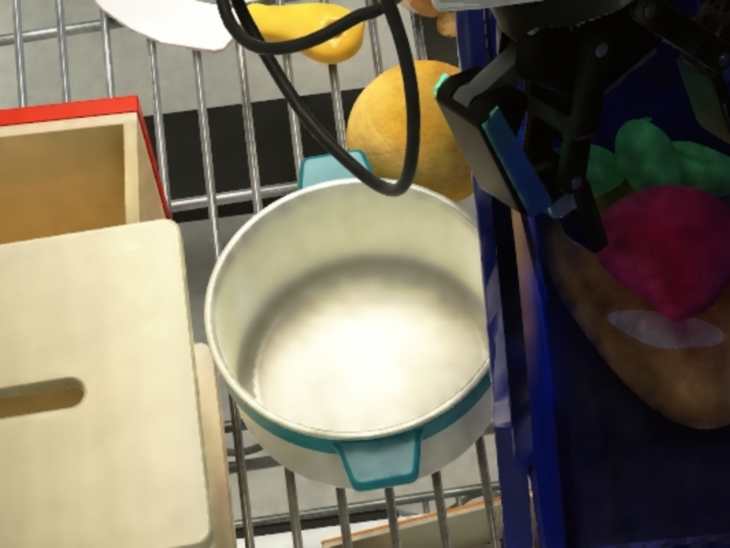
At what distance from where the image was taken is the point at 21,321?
1.400m

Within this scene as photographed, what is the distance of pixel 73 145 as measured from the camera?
4.835 feet

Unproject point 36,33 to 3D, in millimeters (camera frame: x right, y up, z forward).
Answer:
(-149, 109, 1614)

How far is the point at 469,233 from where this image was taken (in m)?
1.467

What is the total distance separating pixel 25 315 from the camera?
1401 mm

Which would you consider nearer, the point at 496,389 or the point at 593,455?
the point at 496,389

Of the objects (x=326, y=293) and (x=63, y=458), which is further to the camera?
(x=326, y=293)

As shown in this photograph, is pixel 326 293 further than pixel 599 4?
Yes

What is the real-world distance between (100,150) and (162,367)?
0.133 metres

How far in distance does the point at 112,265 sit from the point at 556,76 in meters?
0.202

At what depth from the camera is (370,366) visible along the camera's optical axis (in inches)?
58.91

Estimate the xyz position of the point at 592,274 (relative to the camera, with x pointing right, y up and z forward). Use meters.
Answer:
(0.093, 0.000, 1.457)

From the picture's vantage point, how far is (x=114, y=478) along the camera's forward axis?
1.358m

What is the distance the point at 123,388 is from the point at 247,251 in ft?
0.397

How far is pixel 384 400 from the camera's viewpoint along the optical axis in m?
1.487

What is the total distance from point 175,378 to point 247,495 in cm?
11.1

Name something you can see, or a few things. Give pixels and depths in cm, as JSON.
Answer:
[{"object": "plush vegetable", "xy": [658, 229], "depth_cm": 141.2}]

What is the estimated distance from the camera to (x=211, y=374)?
1493mm
